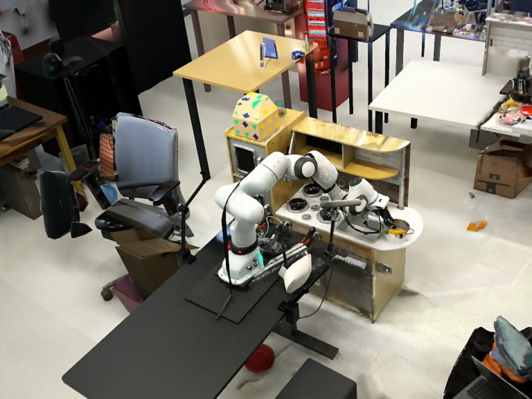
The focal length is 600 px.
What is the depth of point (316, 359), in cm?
320.4
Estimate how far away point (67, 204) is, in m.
3.676
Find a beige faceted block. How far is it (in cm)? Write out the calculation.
Location: (257, 119)
Endpoints: (234, 110), (279, 123)
Size in the image = sqrt((279 - 234)**2 + (123 - 110)**2) = 47 px
Physical size ~ 25.5 cm
Distance from the camera = focal length * physical size / size in the image = 600 * 25.5 / 47 = 325.5 cm
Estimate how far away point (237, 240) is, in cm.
261.8
